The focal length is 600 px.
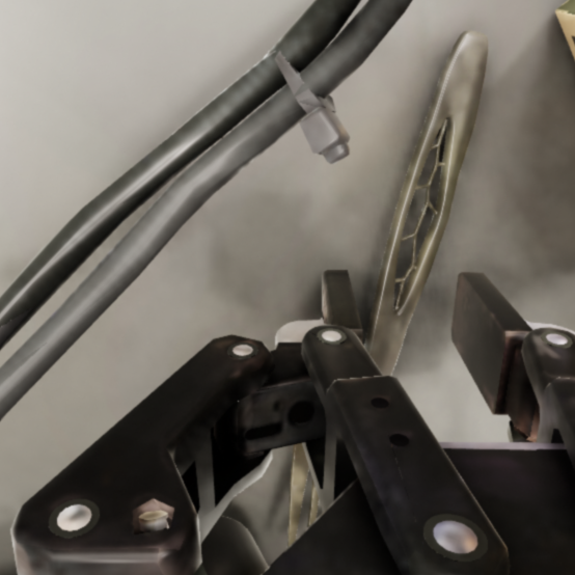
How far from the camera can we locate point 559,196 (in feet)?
0.573

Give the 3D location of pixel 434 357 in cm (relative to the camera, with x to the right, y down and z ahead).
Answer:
(4.7, 2.2, 19.6)

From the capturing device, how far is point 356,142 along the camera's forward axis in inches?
5.88

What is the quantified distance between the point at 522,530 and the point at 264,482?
0.439ft

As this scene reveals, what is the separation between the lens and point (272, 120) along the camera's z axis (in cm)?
7.5

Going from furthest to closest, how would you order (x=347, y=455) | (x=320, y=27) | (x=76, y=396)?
(x=76, y=396) > (x=347, y=455) > (x=320, y=27)

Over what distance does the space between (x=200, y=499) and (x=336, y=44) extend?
7.7cm

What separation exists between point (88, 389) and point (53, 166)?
6.6 cm

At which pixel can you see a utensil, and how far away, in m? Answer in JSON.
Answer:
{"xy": [470, 70], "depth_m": 0.143}

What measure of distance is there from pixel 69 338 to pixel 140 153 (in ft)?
0.217

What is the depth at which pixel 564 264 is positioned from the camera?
18.9cm

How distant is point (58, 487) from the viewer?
0.083 m

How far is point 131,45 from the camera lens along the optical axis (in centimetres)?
12.4

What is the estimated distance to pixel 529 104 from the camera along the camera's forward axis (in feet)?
0.512

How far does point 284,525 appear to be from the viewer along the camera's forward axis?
8.68 inches

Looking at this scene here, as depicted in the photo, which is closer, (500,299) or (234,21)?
(234,21)

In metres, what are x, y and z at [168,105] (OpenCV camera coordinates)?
(-0.027, -0.041, 0.133)

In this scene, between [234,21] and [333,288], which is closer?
[234,21]
